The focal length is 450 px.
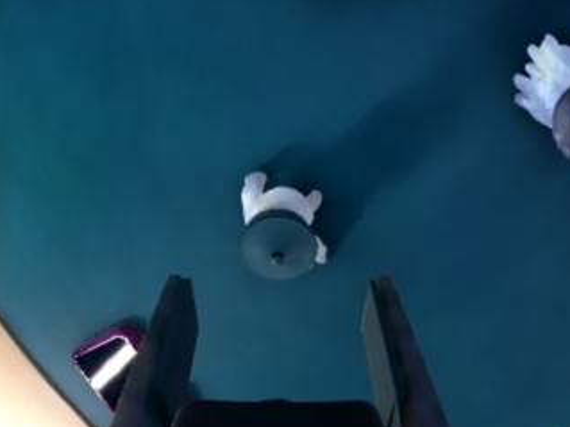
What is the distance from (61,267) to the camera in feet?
0.886

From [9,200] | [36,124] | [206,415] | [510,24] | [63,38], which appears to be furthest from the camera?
[9,200]

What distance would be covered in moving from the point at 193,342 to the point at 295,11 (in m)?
0.129

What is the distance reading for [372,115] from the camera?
0.556ft

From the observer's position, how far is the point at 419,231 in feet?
0.585

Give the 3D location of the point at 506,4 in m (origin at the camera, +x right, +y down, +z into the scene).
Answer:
(0.081, -0.076, 0.137)

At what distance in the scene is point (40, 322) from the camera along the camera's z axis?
0.306 metres

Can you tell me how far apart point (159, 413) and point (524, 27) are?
0.555 ft

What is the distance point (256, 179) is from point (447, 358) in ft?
0.395

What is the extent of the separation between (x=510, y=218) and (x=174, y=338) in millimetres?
133

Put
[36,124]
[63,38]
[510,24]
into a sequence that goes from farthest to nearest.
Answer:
1. [36,124]
2. [63,38]
3. [510,24]

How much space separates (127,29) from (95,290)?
16.1 cm

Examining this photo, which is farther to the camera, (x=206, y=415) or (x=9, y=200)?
(x=9, y=200)

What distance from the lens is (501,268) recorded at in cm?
17.0

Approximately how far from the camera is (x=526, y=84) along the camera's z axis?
136mm

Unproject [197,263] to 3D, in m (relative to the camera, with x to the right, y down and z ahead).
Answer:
(-0.045, 0.026, 0.225)

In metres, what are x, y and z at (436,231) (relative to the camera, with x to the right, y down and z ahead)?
(0.062, 0.007, 0.175)

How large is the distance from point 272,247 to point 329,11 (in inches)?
3.67

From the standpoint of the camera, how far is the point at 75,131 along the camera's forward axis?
0.227 m

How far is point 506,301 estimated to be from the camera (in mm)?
173

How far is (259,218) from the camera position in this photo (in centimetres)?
15.2

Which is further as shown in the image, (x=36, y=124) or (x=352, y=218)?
(x=36, y=124)

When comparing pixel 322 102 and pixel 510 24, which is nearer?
pixel 510 24
